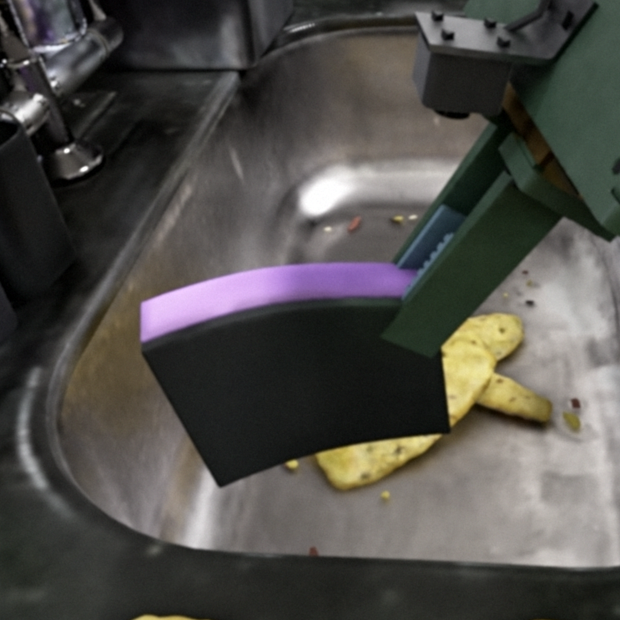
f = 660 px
Camera-to-purple sponge at pixel x=248, y=370 range (cm)? Answer in JSON.
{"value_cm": 24.5}
How far does the spot at x=565, y=213 lie from the point of view of this shot (cm)? Answer in JSON.
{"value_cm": 18.5}
How far is the yellow speckled slice at pixel x=507, y=397 from me, looking through this camera (cm)? Answer in JSON.
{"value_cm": 46.8}
